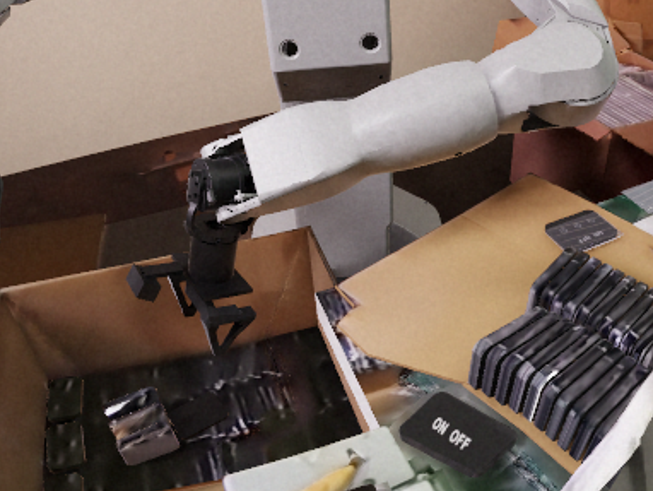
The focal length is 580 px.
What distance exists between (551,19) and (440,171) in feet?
5.601

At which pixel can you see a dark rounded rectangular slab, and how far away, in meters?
(479, 354), 0.489 meters

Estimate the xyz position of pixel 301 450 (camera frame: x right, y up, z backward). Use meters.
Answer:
(-0.034, -0.303, -0.817)

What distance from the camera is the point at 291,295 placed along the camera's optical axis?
962 mm

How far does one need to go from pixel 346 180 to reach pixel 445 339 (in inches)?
7.95

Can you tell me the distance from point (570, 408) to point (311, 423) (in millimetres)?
492

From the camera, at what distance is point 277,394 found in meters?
0.904

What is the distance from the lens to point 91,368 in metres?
0.948

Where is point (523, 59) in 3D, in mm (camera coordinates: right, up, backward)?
(217, 197, -580)

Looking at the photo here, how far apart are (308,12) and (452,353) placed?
1.677ft

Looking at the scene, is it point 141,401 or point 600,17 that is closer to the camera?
point 600,17

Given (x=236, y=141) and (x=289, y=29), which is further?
(x=289, y=29)

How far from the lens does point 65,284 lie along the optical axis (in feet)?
2.738

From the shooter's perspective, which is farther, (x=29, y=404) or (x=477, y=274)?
(x=29, y=404)

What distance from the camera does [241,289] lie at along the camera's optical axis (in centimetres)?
68.7

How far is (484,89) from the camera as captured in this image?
589mm

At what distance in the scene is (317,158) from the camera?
0.600 meters

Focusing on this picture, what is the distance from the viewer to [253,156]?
24.31 inches
